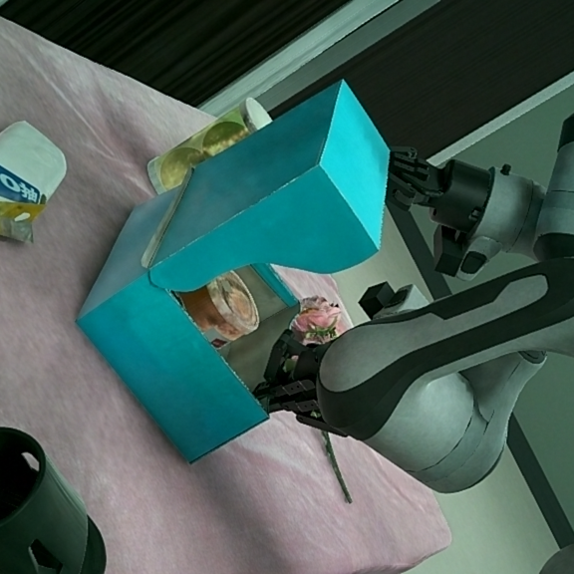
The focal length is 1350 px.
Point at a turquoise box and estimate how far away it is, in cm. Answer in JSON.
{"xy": [237, 197], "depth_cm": 130.3}
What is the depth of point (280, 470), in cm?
156.7
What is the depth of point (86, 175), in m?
1.518
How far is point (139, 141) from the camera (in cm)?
170.8
